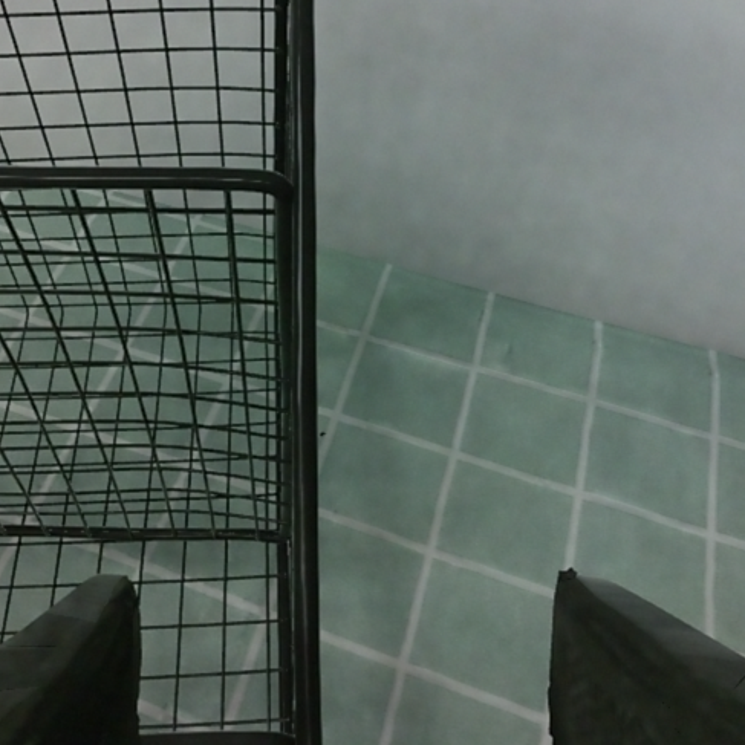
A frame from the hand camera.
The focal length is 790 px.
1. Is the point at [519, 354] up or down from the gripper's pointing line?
Down
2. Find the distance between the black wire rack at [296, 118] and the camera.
Approximately 12.9cm
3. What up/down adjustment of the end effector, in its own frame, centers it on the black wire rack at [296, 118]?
6.6cm up
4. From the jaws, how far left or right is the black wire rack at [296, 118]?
0.6cm to the left
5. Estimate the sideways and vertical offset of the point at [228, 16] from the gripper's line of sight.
3.0cm to the left, 11.8cm up
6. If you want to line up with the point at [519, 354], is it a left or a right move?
Right
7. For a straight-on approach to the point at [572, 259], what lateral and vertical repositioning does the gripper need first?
10.7cm to the right, 2.7cm up
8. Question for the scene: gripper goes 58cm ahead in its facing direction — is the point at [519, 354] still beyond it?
No
